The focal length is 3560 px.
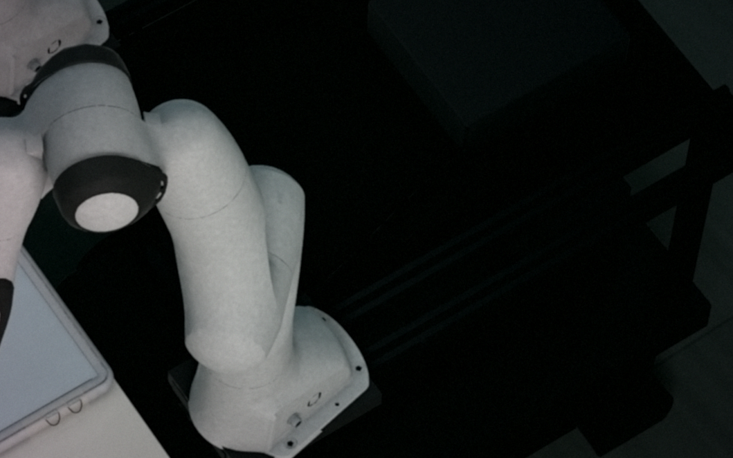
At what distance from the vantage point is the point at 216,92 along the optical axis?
464.0 cm

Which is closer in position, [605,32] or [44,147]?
[44,147]

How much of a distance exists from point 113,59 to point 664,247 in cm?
150.0

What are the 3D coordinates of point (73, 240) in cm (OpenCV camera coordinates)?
(-44.2, 1.7, 538.2)

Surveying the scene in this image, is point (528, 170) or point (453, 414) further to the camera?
point (453, 414)

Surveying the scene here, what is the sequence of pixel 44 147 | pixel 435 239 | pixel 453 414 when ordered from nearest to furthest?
pixel 44 147 → pixel 435 239 → pixel 453 414

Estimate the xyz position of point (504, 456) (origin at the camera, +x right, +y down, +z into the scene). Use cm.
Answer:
(20.0, 32.8, 513.6)

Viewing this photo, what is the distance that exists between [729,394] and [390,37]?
0.96m

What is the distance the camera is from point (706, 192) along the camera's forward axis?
482.8 cm

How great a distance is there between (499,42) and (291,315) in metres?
0.62

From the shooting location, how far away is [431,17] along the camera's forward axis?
182.01 inches

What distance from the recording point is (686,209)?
16.000 ft

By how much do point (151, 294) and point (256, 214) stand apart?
1.23 meters

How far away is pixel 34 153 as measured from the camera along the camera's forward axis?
379.7 cm

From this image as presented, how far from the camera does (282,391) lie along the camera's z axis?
4.25m

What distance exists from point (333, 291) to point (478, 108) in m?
0.30

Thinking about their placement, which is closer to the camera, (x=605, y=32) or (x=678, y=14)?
(x=605, y=32)

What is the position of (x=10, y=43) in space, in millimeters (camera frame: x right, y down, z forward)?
(-448, -233, 4490)

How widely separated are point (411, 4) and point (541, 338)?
65.2cm

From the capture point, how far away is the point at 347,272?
4510mm

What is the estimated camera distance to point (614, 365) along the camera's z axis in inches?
199.02

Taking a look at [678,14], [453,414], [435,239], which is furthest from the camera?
[678,14]

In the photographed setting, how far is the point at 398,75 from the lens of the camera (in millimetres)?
4660
